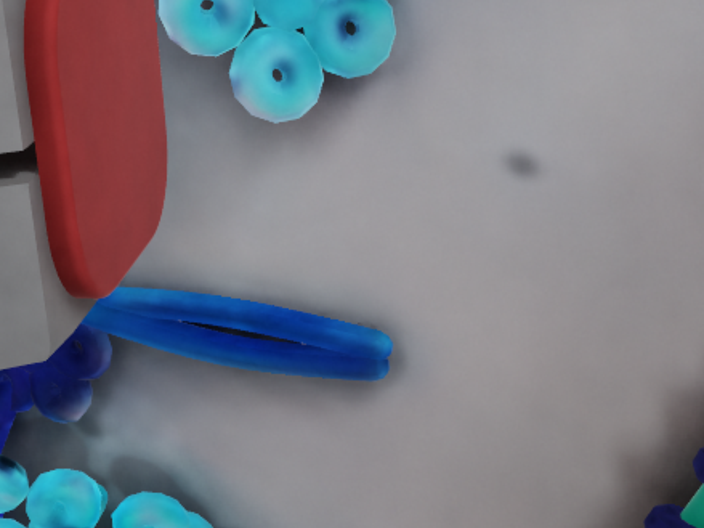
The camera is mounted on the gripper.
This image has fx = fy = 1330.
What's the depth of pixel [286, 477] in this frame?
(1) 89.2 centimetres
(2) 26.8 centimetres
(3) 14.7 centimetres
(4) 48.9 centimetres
2
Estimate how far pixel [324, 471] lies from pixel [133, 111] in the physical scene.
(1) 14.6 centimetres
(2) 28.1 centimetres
1
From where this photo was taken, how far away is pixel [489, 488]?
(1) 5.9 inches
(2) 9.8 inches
2
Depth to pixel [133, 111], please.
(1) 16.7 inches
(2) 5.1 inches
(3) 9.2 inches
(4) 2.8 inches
2
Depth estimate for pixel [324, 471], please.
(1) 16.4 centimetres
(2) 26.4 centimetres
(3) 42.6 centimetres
2
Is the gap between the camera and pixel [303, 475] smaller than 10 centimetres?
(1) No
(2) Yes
1
